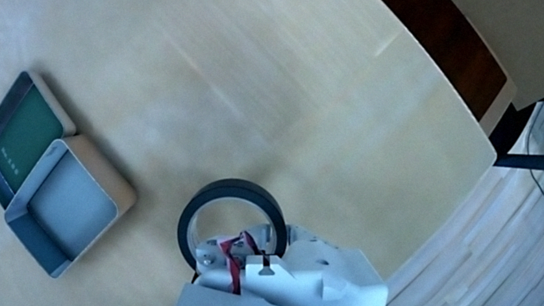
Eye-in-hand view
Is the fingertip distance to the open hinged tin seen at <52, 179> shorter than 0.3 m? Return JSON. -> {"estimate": true}
